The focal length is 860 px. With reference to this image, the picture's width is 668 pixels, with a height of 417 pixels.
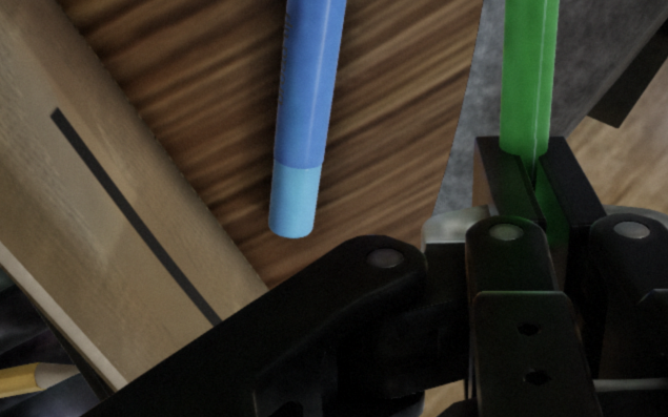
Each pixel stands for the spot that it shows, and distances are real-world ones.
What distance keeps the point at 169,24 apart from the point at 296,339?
17.9 centimetres

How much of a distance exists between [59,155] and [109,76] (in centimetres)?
5.9

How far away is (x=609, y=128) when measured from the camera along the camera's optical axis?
4.262 feet

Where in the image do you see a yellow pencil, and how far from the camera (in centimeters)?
(15, 383), 24.8 centimeters

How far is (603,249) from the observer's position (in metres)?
0.122

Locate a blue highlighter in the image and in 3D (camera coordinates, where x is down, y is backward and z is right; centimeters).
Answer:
(316, 4), at (-5.7, -24.3, -0.5)

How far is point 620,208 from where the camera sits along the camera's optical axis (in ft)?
0.474

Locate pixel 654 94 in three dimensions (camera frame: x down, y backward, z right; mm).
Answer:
(-170, -1274, 476)

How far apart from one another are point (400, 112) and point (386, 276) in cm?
16.4

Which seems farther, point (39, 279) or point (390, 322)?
point (39, 279)

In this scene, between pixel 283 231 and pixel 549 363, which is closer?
pixel 549 363

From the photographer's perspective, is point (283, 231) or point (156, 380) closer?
point (156, 380)

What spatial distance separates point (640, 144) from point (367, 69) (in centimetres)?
114.2

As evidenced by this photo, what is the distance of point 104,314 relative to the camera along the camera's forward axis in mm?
202

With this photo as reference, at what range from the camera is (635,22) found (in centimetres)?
78.6

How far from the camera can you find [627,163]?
4.361 ft

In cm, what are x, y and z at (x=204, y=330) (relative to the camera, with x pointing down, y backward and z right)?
(3.5, -24.6, -3.7)

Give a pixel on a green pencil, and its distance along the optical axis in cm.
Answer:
(533, 47), 14.8 cm

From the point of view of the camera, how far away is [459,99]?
27.3 cm

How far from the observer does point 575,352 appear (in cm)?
9.4
